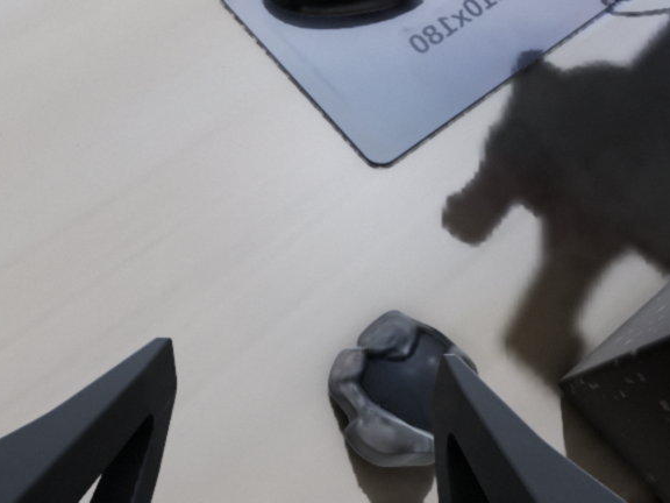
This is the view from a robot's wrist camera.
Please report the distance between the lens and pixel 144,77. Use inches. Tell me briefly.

Roughly 13 inches.

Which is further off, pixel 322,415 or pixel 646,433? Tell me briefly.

That would be pixel 322,415.

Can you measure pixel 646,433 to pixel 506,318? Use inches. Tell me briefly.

About 3 inches apart.

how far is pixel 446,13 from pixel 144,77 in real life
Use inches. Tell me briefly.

Close to 7 inches.

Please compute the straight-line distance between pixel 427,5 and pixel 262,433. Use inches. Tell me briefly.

It comes to 11 inches.

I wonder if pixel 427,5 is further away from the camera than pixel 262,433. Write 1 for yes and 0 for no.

1

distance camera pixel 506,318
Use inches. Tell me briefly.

It's 11 inches away.

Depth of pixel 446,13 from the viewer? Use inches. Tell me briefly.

13 inches or so.

